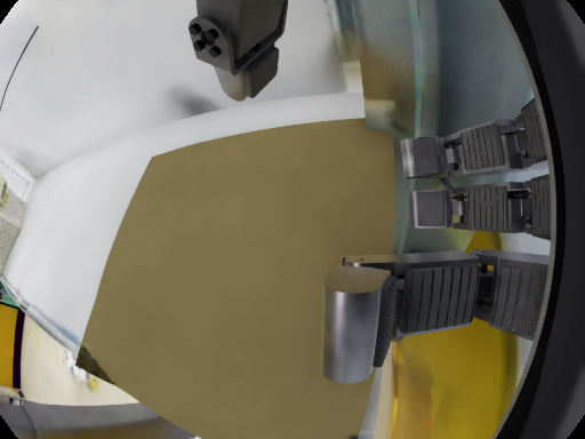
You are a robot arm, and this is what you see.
further back: the point at 306,431 or the point at 131,340: point at 131,340
depth at the point at 509,207 (inches): 3.3
extra depth of the point at 370,150 over the point at 241,71 (inches): 3.3
dist the point at 509,207 to the point at 131,340 (inches): 9.4
the point at 371,157 range from camera (inches): 6.1
